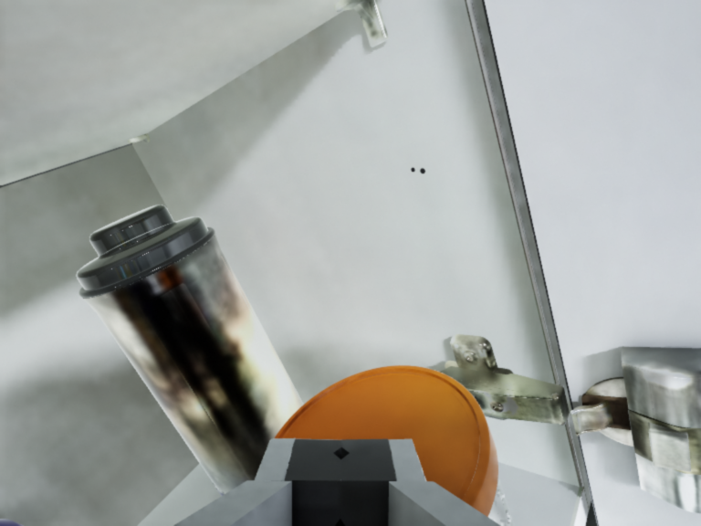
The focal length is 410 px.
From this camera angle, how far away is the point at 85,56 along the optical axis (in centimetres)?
9.3

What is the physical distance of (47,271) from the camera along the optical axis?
0.260m

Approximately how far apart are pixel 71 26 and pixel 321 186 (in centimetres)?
13.6

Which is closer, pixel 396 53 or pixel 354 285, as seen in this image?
pixel 396 53

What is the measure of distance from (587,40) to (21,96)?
0.149 m

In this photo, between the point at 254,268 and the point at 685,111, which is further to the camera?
the point at 254,268

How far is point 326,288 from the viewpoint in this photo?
0.813ft

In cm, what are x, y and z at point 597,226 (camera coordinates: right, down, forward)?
(8.1, -1.2, 13.3)

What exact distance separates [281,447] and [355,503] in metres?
0.018

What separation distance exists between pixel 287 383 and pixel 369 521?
0.669 ft

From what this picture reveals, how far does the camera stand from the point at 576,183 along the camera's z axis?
5.12 inches

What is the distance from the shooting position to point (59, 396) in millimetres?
262

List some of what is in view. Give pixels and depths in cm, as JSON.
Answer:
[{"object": "flask", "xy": [179, 308], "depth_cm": 20.7}]

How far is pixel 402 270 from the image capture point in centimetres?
20.3

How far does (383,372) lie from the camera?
158 mm

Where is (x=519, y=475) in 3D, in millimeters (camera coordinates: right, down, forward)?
(93, 117, 223)

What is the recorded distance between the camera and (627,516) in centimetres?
18.8

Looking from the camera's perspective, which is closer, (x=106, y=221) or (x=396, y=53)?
(x=396, y=53)
